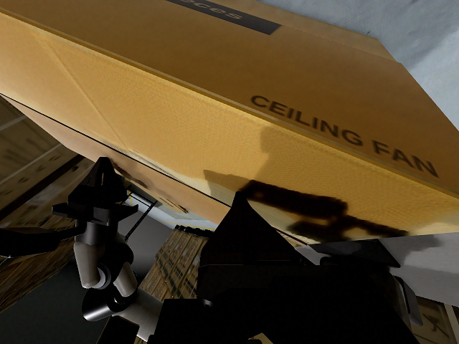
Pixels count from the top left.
The distance from the camera to the spot at (396,241) comes out to 27.9 cm.
The spot at (90,245) lies roughly 27.6 cm from the fingertips.
In the pointing direction, the distance still to close between the jaws and the spot at (276,27) is 13.1 cm.
The left/right displacement of the spot at (276,27) relative to the tool tip is 4.7 cm to the right.
